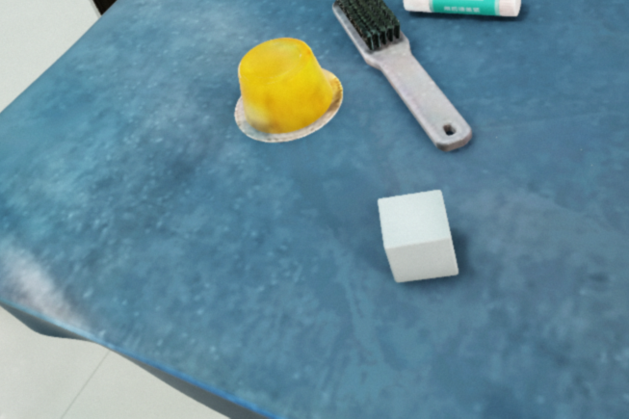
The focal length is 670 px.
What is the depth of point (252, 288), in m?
0.42
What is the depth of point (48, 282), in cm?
46.0
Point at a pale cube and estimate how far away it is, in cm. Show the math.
Position in the image: (404, 219)
Opposite edges: (410, 193), (424, 279)
Span in pixels = √((424 - 410)² + (279 - 193)²) = 87 px
True span ≈ 5.0 cm
Depth = focal length · true span / span in pixels = 670 · 5.0 / 87 = 38.5 cm
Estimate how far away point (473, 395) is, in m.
0.34
